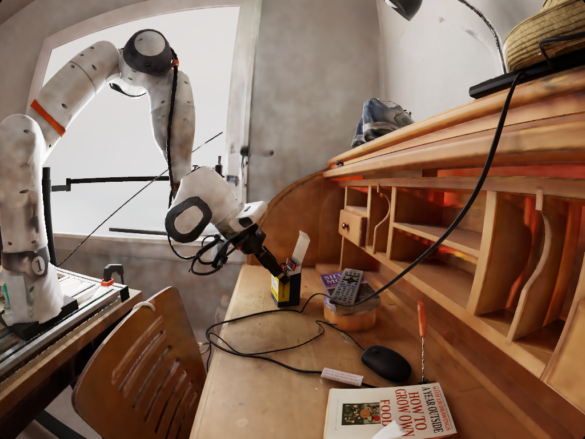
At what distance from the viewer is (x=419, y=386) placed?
0.289 meters

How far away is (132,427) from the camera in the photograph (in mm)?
262

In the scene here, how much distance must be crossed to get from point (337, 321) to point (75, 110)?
71.4 centimetres

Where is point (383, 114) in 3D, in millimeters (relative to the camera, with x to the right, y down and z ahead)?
(204, -236, 503)

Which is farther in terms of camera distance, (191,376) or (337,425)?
(191,376)

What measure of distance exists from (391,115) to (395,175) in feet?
0.474

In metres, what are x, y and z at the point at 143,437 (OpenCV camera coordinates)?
(-0.270, 0.393, 0.271)

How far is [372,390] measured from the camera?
11.86 inches

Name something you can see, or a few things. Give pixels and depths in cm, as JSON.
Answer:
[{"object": "black power cord", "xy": [343, 375], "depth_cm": 33.3}, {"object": "grey remote control", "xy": [351, 278], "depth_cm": 58.9}, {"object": "orange container", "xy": [367, 322], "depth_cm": 49.8}, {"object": "black computer mouse", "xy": [389, 366], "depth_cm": 34.6}]

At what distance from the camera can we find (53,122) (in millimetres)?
313

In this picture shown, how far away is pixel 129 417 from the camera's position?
0.270m

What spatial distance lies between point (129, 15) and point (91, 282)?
4.217 ft

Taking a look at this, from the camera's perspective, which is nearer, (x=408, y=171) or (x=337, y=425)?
(x=337, y=425)

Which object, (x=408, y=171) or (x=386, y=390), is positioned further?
(x=408, y=171)

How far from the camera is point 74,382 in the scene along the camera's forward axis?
314 millimetres

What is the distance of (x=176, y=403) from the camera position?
426mm

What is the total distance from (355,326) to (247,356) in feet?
0.778

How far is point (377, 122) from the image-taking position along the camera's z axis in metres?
0.503
